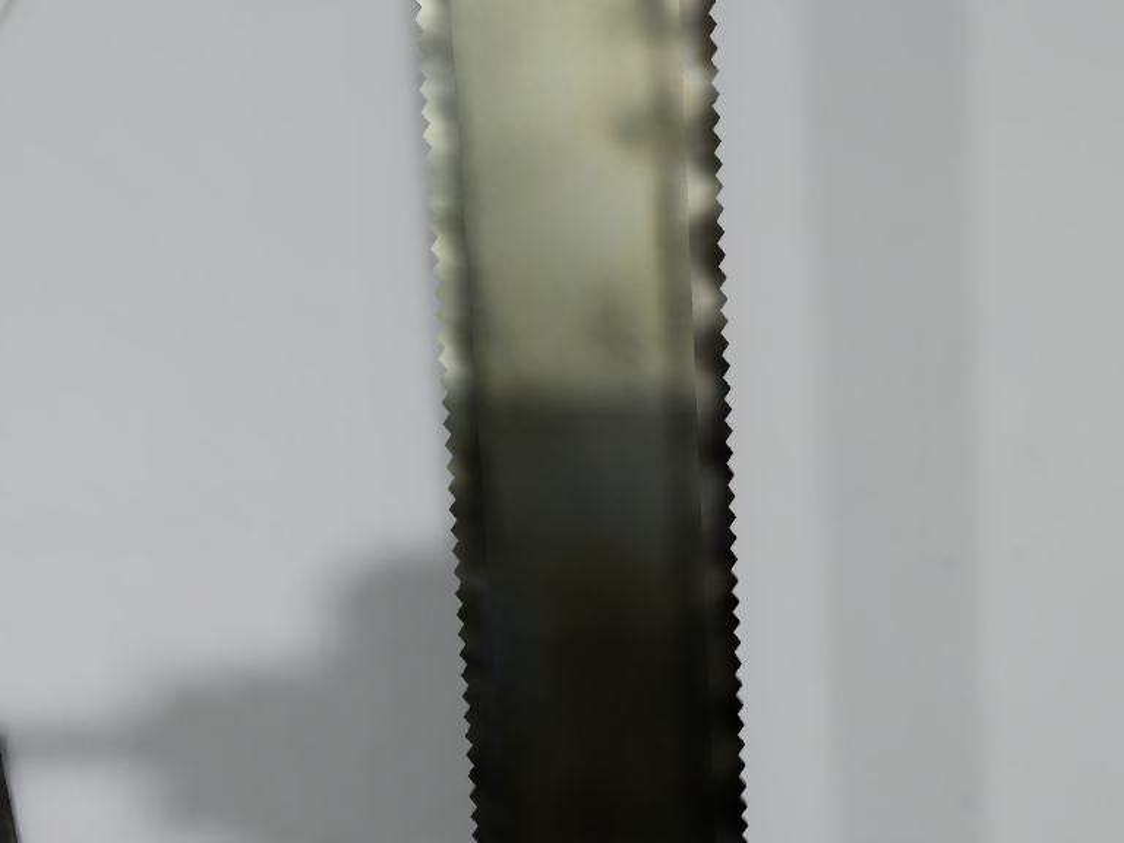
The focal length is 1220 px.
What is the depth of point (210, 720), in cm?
15.6
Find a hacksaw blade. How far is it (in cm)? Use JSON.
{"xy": [608, 201], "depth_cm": 7.8}
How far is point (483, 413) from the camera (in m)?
0.080
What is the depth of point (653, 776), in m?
0.083
